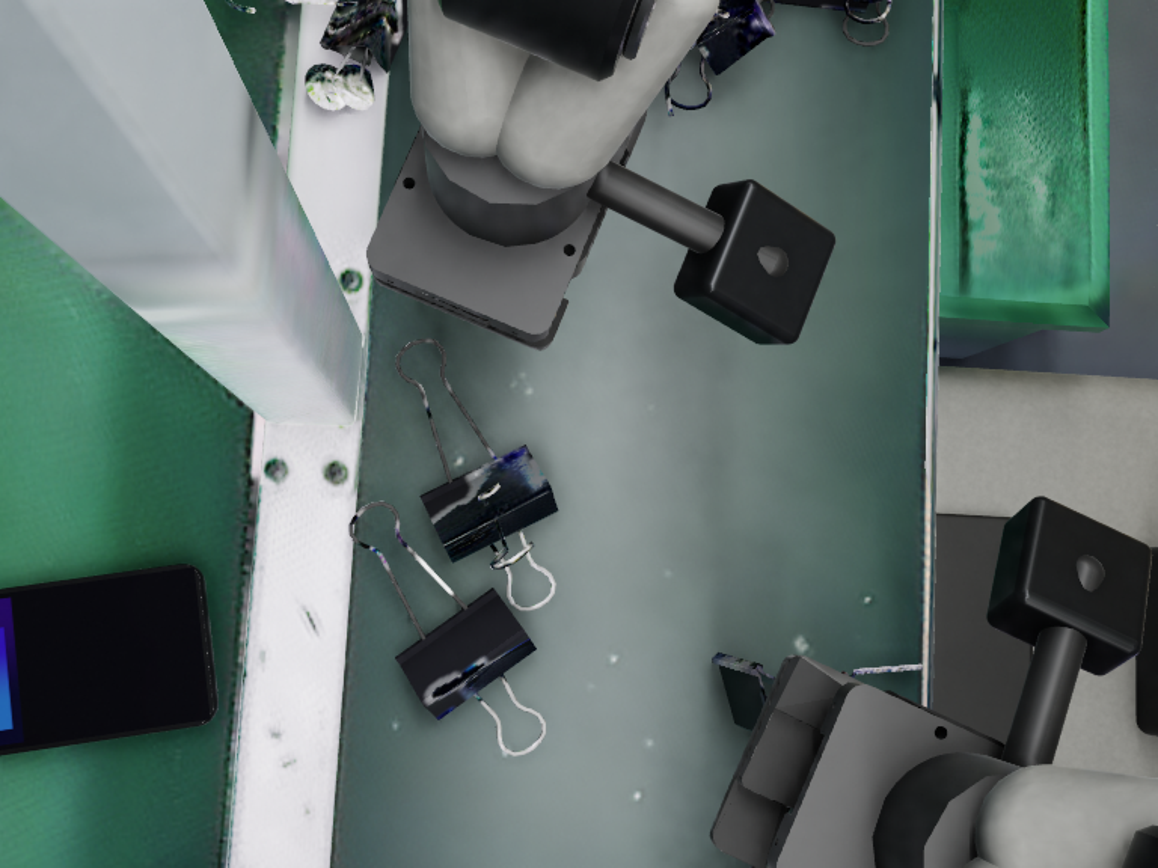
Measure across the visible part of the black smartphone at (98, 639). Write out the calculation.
Actual size ≈ 6.9 cm
Edges: (90, 575), (112, 739)
Apparent size = √((112 - 90)² + (739 - 575)²) = 165 px
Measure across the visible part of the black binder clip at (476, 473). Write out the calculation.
Actual size ≈ 5.1 cm
Edges: (422, 501), (527, 448)
Apparent size = √((527 - 422)² + (501 - 448)²) = 118 px
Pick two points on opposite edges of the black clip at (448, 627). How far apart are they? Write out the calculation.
Actual size ≈ 5.1 cm
Edges: (398, 661), (499, 594)
Apparent size = √((499 - 398)² + (661 - 594)²) = 121 px
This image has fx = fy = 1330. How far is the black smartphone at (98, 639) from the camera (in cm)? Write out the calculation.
Depth = focal length × actual size / apparent size = 1330 × 6.9 / 165 = 55.6 cm
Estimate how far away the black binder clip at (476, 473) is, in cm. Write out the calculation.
Depth = focal length × actual size / apparent size = 1330 × 5.1 / 118 = 57.5 cm
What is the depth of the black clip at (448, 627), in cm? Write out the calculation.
Depth = focal length × actual size / apparent size = 1330 × 5.1 / 121 = 56.1 cm
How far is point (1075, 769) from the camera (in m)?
0.35
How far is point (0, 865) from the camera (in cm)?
55.2
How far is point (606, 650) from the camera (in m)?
0.58
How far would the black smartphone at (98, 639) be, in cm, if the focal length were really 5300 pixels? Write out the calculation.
Depth = focal length × actual size / apparent size = 5300 × 6.9 / 165 = 221.6 cm
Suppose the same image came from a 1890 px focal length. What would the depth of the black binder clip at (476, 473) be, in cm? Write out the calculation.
Depth = focal length × actual size / apparent size = 1890 × 5.1 / 118 = 81.7 cm
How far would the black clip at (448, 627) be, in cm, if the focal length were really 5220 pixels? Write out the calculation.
Depth = focal length × actual size / apparent size = 5220 × 5.1 / 121 = 220.0 cm
